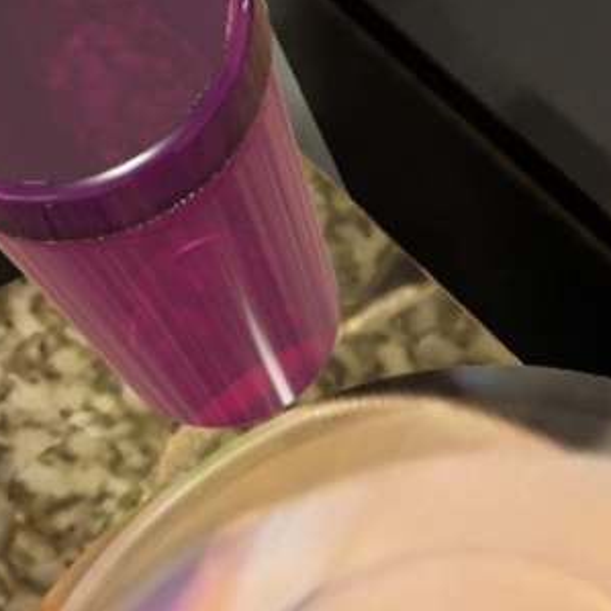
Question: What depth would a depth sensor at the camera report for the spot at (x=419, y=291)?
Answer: Its depth is about 104 centimeters.

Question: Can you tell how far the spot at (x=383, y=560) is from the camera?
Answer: It's 95 centimeters away.

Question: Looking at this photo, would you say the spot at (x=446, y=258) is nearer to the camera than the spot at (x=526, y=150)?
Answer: no

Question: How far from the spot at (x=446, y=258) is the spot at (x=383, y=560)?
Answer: About 34 centimeters apart.

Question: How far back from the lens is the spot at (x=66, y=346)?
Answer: Estimated at 106 centimeters.

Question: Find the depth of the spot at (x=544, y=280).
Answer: About 117 centimeters from the camera.

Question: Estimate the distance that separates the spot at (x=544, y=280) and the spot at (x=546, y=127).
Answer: Straight line: 10 centimeters.

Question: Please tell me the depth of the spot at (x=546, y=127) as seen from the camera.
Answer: It's roughly 108 centimeters from the lens.

